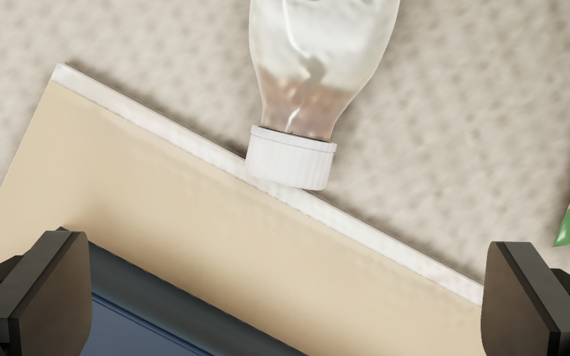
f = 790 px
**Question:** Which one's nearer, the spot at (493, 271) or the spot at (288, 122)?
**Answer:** the spot at (493, 271)

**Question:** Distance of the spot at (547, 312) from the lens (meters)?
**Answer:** 0.118 m

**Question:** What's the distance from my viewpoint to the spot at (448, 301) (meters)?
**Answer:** 0.305 m

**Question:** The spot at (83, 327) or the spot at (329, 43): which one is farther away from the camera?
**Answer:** the spot at (329, 43)

